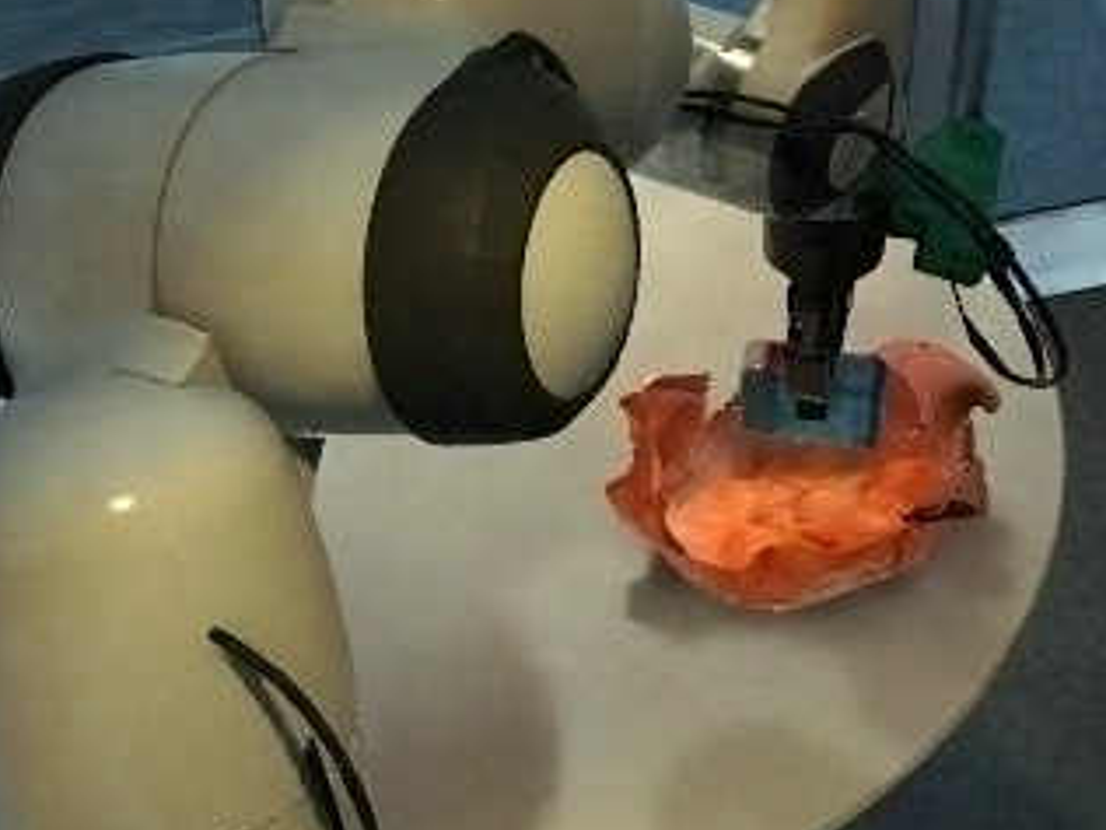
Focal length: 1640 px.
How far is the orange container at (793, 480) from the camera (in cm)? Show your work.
Real span ≈ 25.1 cm
Endpoints: (613, 509), (976, 452)
Span in pixels = √((976 - 613)² + (509 - 452)²) = 367 px
Distance from the camera = focal length × real span / span in pixels = 1640 × 25.1 / 367 = 112.2 cm
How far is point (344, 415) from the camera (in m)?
0.454
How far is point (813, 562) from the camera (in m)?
1.101
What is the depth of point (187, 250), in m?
0.439
